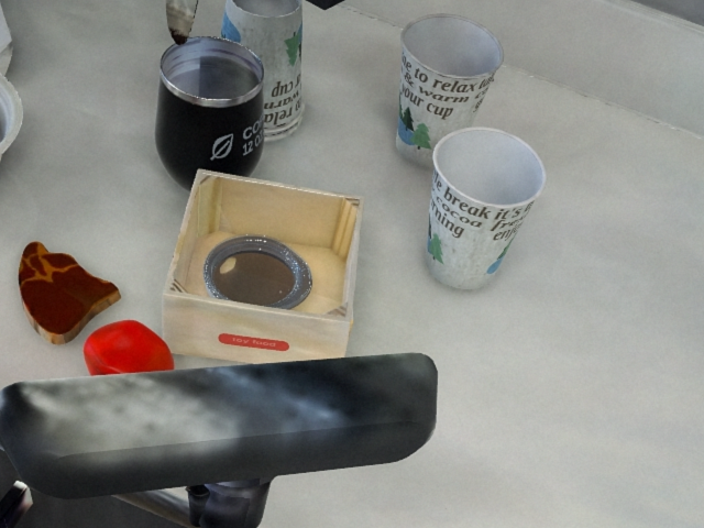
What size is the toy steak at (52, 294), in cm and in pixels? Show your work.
Physical size ≈ 6.7 cm
Edge pixels: (18, 272), (91, 319)
Size in pixels = sqrt((91 - 18)^2 + (319 - 272)^2) = 87 px
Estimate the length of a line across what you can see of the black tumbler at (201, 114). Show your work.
Physical size ≈ 8.4 cm
Edge pixels: (156, 114), (263, 114)
Size in pixels = 263 - 156 = 107 px
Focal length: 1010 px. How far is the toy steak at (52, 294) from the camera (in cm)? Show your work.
Depth = focal length * physical size / size in pixels = 1010 * 6.7 / 87 = 77.8 cm
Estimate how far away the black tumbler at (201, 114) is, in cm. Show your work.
Depth = focal length * physical size / size in pixels = 1010 * 8.4 / 107 = 79.3 cm
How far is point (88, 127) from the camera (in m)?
0.884
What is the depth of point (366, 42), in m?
1.035
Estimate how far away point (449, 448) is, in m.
0.742
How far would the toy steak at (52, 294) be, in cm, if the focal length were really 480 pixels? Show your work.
Depth = focal length * physical size / size in pixels = 480 * 6.7 / 87 = 37.0 cm
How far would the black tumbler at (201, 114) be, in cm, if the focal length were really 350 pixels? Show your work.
Depth = focal length * physical size / size in pixels = 350 * 8.4 / 107 = 27.5 cm
